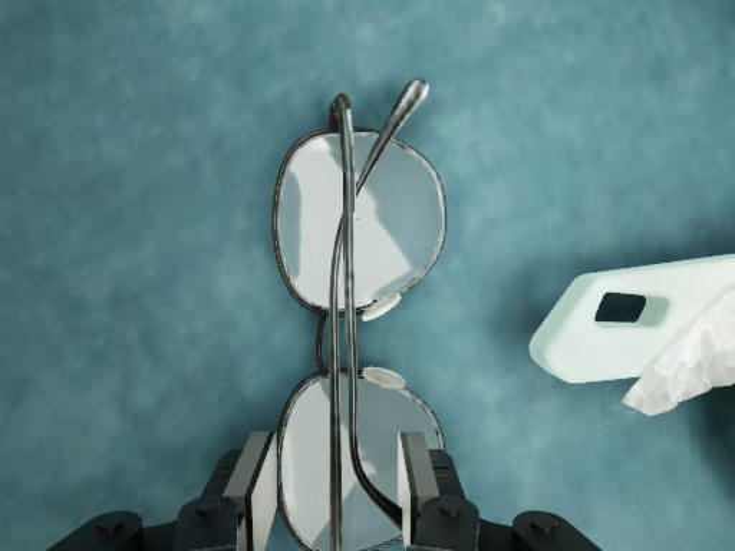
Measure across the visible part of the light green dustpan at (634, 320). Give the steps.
Actual size ≈ 3.7 cm
Edges: (627, 268), (647, 414)
Size in pixels = sqrt((647 - 627)^2 + (414 - 268)^2) = 147 px
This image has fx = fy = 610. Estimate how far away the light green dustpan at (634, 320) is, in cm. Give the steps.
Depth = focal length * actual size / size in pixels = 610 * 3.7 / 147 = 15.4 cm
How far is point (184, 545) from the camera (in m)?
0.116
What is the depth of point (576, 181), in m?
0.182
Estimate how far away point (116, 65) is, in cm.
17.0
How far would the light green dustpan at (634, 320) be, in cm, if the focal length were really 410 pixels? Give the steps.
Depth = focal length * actual size / size in pixels = 410 * 3.7 / 147 = 10.3 cm
